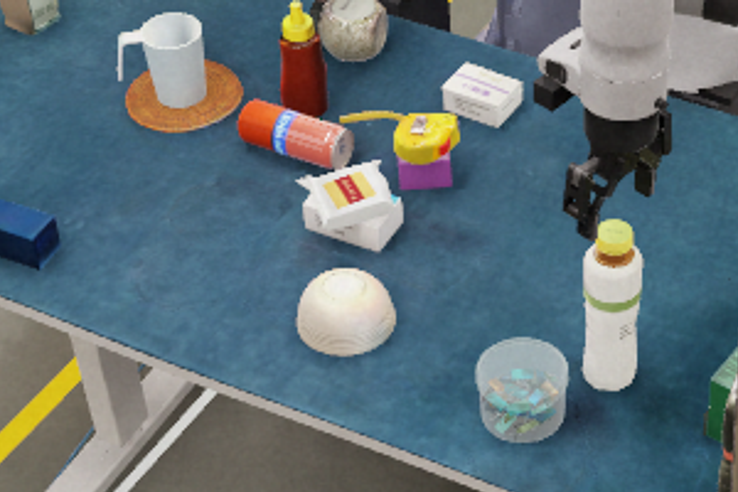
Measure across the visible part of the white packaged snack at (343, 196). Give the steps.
True span ~ 9.2 cm
Edge pixels: (314, 204), (388, 185)
Apparent span = sqrt((388 - 314)**2 + (204 - 185)**2) = 76 px
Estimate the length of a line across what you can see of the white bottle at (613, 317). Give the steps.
True span ~ 5.5 cm
Edge pixels: (586, 317), (636, 317)
Apparent span = 636 - 586 = 50 px
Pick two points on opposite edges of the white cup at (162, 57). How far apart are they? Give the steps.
True span ~ 11.5 cm
Edge pixels: (162, 14), (162, 102)
Apparent span = 102 - 14 = 88 px
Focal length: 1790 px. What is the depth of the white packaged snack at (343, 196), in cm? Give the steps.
Distance from the camera = focal length * true span / apparent span = 1790 * 9.2 / 76 = 216.7 cm
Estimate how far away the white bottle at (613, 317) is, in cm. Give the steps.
Distance from the camera = focal length * true span / apparent span = 1790 * 5.5 / 50 = 196.9 cm
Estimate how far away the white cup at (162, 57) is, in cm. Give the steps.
Distance from the camera = focal length * true span / apparent span = 1790 * 11.5 / 88 = 233.9 cm
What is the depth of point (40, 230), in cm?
215.1
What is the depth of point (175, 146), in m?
2.34
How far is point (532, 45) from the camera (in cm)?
266.7
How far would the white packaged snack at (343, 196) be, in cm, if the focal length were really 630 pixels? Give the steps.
Distance from the camera = focal length * true span / apparent span = 630 * 9.2 / 76 = 76.3 cm
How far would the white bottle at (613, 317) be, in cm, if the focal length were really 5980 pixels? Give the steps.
Distance from the camera = focal length * true span / apparent span = 5980 * 5.5 / 50 = 657.8 cm
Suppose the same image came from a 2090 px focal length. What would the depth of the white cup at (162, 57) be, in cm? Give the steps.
Distance from the camera = focal length * true span / apparent span = 2090 * 11.5 / 88 = 273.1 cm
